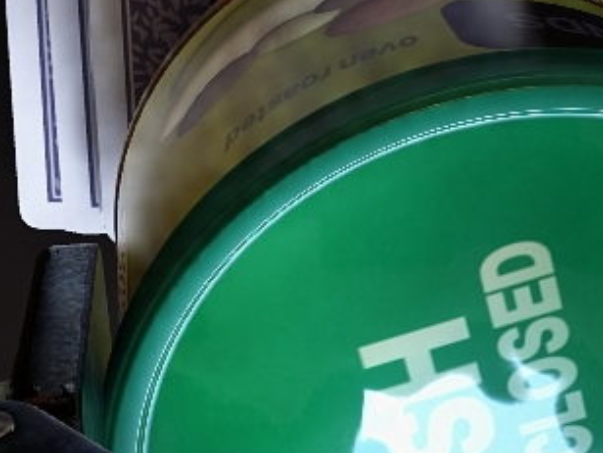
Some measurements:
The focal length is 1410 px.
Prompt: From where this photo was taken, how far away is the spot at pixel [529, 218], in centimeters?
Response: About 13.7 centimeters from the camera.

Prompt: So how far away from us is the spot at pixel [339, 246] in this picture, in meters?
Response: 0.136 meters from the camera.

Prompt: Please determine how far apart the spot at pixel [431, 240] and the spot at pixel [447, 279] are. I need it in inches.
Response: Somewhere around 0.2 inches.

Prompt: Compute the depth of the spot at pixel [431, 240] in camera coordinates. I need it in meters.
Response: 0.137 meters.

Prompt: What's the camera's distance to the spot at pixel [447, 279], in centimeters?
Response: Around 13.9 centimeters.

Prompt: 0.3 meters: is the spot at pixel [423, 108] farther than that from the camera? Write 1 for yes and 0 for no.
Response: 0

